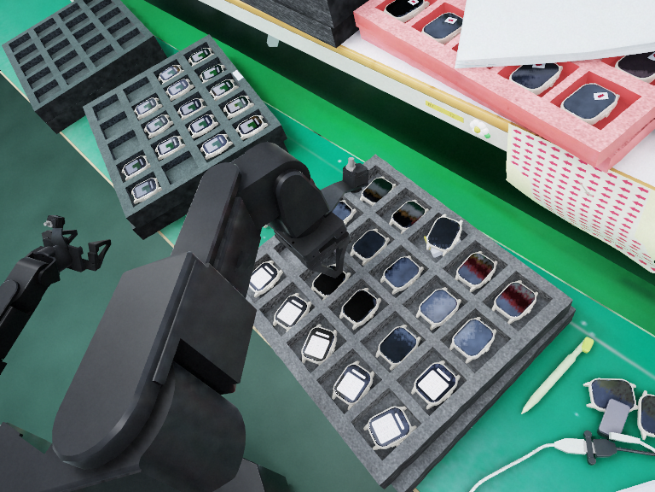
Please determine whether the foam tray at <101, 50> is closer to the camera than the watch at <479, 271>. Yes or no? no
Please report the distance between the lens and the beige smartwatch at <429, 385>. approx. 59.6 cm
Can you tell if the point at <648, 14> is closer to the camera than the point at <72, 243>? Yes or no? yes
Is the point at <264, 314> farther from the camera than the point at <631, 462>, or is it the other way around? the point at <264, 314>
Which of the point at <579, 360> and the point at <591, 195> is at the greater distance from the camera? the point at <579, 360>
